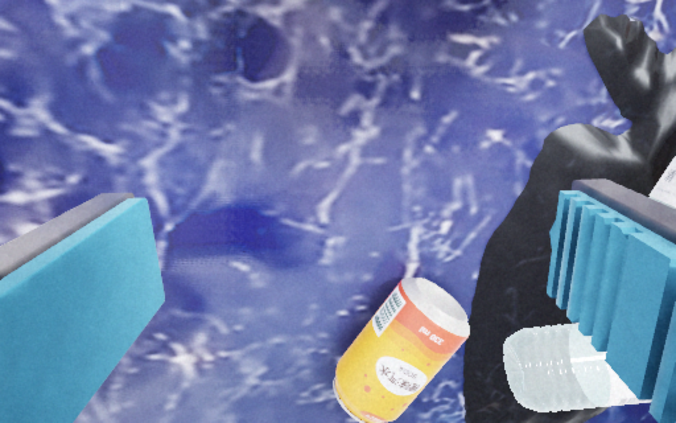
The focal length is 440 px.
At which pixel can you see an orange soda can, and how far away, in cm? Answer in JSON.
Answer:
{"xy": [413, 329], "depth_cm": 32.3}

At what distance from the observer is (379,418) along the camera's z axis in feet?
1.131

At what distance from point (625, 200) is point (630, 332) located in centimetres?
2.0

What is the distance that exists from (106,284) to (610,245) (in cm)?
7.4

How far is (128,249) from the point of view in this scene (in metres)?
0.073

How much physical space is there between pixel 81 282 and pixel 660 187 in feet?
1.200

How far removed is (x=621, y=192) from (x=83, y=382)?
0.277 ft

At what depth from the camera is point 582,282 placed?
0.234 ft

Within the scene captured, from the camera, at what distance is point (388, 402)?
0.339 meters

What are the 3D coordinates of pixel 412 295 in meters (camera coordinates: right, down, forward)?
(0.056, 0.063, 0.332)

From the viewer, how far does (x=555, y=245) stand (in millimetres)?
80

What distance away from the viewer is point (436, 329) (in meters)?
0.319

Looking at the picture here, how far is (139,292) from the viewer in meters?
0.076

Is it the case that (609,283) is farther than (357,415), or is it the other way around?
(357,415)

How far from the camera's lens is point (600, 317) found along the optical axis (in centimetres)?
6.6

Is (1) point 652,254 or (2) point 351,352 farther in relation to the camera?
(2) point 351,352

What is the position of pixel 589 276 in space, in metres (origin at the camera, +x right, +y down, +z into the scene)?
(0.039, 0.010, 0.068)

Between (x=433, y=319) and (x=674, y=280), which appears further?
(x=433, y=319)
